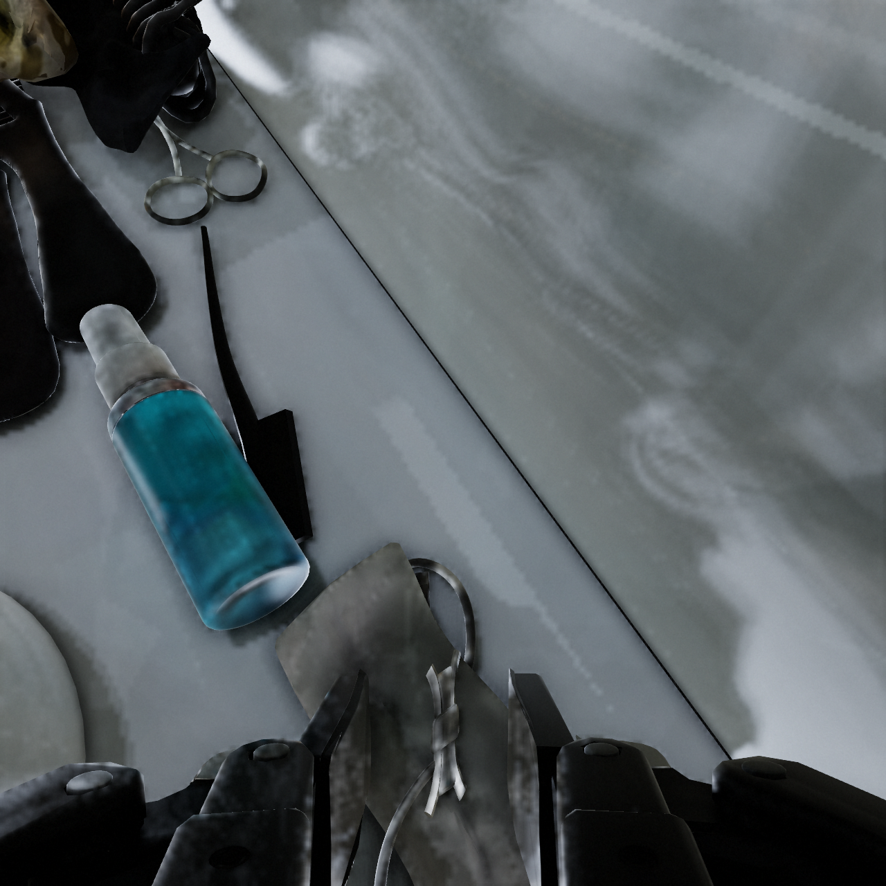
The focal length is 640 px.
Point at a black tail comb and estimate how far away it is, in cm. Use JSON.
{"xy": [277, 449], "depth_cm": 18.4}
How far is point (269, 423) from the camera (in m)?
0.19
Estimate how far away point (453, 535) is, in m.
0.18
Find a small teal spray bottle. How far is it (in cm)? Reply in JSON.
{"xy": [210, 544], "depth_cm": 14.4}
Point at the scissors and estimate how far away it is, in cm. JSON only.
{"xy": [194, 218], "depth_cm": 23.2}
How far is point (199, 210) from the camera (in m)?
0.24
